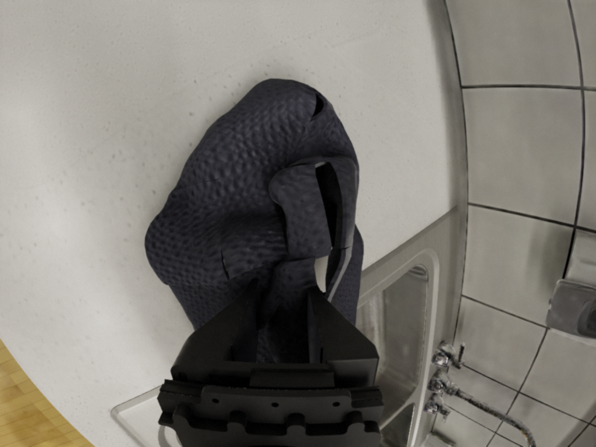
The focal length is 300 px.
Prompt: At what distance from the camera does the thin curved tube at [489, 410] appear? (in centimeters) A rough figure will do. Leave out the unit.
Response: 45

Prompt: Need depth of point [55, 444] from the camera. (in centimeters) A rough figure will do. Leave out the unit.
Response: 78

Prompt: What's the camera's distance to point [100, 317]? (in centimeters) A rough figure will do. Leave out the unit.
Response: 18

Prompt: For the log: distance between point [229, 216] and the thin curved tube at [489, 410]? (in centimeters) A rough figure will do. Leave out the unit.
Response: 66

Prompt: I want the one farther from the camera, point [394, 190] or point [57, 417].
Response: point [57, 417]

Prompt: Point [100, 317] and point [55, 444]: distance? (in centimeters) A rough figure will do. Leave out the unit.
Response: 151

